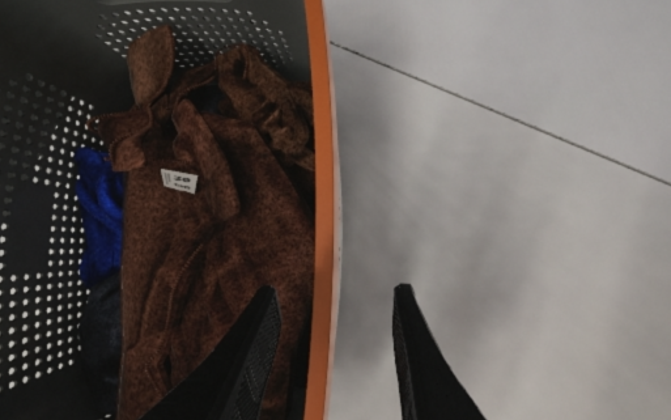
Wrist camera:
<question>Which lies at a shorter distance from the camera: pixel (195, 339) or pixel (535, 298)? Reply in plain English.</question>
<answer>That's pixel (195, 339).</answer>
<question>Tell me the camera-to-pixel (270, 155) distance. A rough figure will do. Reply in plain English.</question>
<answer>I'd estimate 30 centimeters.</answer>
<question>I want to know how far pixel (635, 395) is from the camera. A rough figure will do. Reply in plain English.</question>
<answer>Roughly 32 centimeters from the viewpoint.</answer>
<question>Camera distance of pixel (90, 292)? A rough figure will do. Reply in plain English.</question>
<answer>Approximately 34 centimeters.</answer>
